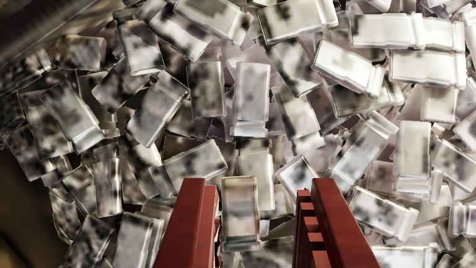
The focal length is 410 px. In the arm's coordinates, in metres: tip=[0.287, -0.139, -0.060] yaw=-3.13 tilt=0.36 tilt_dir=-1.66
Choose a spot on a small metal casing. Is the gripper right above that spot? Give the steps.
Small metal casing: at (234, 220)
Going straight down, the gripper lands at: (252, 210)
Offset right in the picture ≈ -0.004 m
Offset up in the picture ≈ -0.002 m
Picture right, in the arm's axes = (cos(yaw), sin(yaw)) = (cos(-3.13), sin(-3.13)) = (-1.000, -0.012)
Picture up, in the arm's axes = (-sin(yaw), cos(yaw)) = (0.012, -1.000)
Move = offset right * picture right + offset up * picture up = -0.004 * (-1.000, -0.012) + (-0.002) * (0.012, -1.000) = (0.004, 0.002) m
Target = tip + move = (0.287, -0.139) + (0.004, 0.002) = (0.291, -0.137) m
Distance to move = sqrt(0.004^2 + 0.002^2) = 0.004 m
Lined up (within 0.02 m)? 0.004 < 0.02, so yes
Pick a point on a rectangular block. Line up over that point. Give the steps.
Rectangular block: at (292, 11)
Going straight down, the gripper lands at: (252, 210)
Offset right in the picture ≈ 0.009 m
Offset up in the picture ≈ 0.045 m
Picture right, in the arm's axes = (cos(yaw), sin(yaw)) = (cos(-3.13), sin(-3.13)) = (-1.000, -0.012)
Picture up, in the arm's axes = (-sin(yaw), cos(yaw)) = (0.012, -1.000)
Move = offset right * picture right + offset up * picture up = 0.009 * (-1.000, -0.012) + 0.045 * (0.012, -1.000) = (-0.008, -0.045) m
Target = tip + move = (0.287, -0.139) + (-0.008, -0.045) = (0.279, -0.184) m
Distance to move = sqrt((-0.008)^2 + (-0.045)^2) = 0.046 m
Lined up before the move (within 0.02 m)? 0.046 >= 0.02, so no
